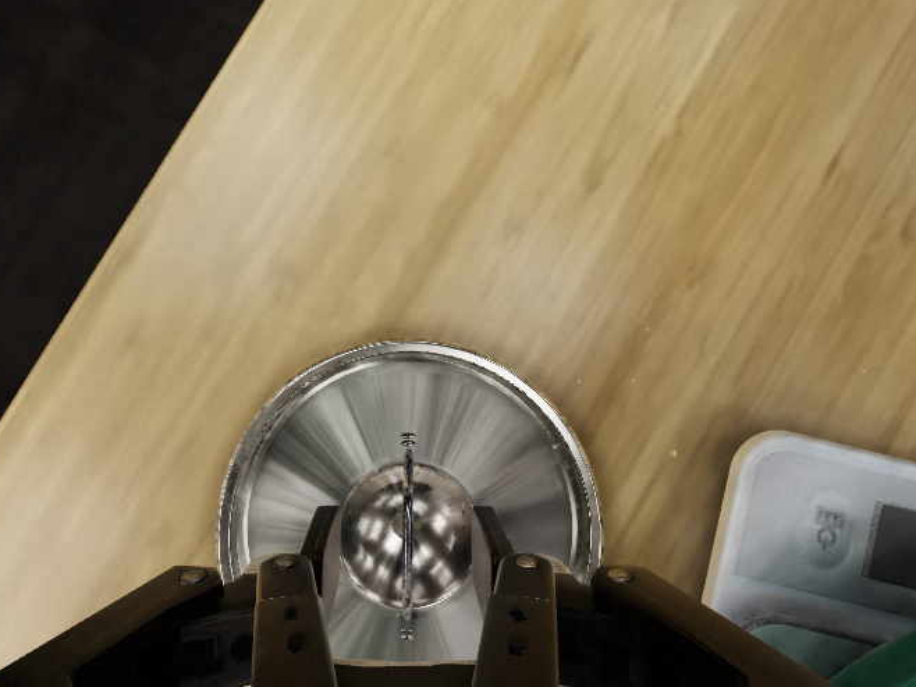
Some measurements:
Aligning the TCP with point (725,3) requires a shift to the right.
The separation between the fingertips and point (844,356) measures 6 inches.
From the hand camera's perspective, point (336,350) is offset from the gripper centerline by 2 inches up.
